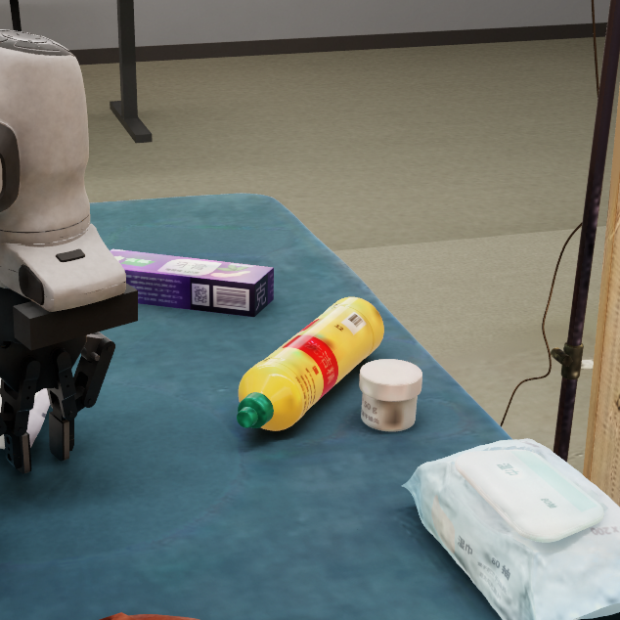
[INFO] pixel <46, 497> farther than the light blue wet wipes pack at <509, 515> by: 5.3 inches
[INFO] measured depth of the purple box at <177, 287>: 52.2 inches
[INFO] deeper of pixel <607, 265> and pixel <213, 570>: pixel <607, 265>
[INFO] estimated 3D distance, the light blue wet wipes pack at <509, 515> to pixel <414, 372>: 10.5 inches
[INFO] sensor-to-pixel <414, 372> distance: 42.6 inches
